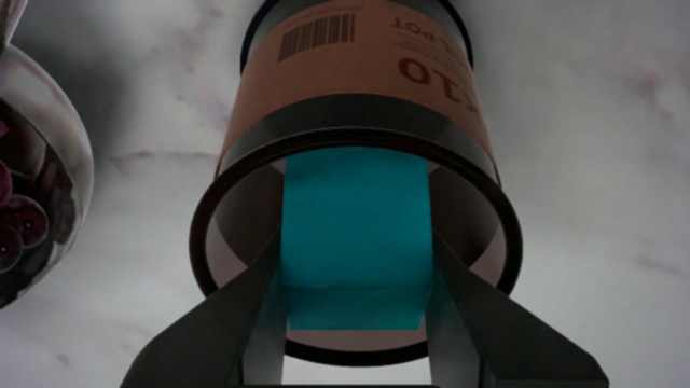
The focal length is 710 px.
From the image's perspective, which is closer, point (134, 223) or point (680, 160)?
point (680, 160)

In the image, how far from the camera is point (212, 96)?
10.68 inches

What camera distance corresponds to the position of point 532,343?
0.14m

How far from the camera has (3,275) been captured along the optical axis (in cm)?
30.2

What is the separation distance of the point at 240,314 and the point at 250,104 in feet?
0.22

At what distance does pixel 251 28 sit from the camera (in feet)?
0.80

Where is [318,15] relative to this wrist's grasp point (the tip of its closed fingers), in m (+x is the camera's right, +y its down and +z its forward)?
(-0.012, -0.069, 0.010)

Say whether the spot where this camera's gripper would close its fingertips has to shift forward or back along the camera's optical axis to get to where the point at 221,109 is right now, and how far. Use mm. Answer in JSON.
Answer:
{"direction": "forward", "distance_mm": 73}

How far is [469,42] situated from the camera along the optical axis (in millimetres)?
248

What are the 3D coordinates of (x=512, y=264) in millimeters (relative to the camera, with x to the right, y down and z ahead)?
(44, 19, 185)

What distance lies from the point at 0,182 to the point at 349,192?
0.481ft

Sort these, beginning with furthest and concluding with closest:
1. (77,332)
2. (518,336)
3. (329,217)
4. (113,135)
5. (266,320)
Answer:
(77,332) > (113,135) > (329,217) > (266,320) > (518,336)

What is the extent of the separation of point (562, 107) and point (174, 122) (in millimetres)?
152

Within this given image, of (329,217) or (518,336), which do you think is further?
(329,217)

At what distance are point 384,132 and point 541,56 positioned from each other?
0.12 metres

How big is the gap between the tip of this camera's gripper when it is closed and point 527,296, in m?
0.17

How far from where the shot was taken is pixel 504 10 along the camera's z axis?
0.25 metres

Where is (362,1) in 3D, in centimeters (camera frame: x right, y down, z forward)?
(0.5, -5.8, 21.4)

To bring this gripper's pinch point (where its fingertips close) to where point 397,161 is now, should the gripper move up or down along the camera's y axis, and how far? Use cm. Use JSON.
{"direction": "up", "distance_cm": 2.4}

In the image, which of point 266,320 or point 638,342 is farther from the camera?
point 638,342

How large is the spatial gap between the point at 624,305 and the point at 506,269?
188 millimetres

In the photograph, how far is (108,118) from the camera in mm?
278

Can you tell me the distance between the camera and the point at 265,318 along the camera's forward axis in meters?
0.16

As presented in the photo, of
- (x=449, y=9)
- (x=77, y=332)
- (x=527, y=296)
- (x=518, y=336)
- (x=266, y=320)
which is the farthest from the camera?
(x=77, y=332)

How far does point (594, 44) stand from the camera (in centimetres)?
25.5

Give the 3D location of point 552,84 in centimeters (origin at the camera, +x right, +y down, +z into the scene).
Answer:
(7.8, -4.1, 26.6)

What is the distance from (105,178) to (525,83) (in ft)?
0.58
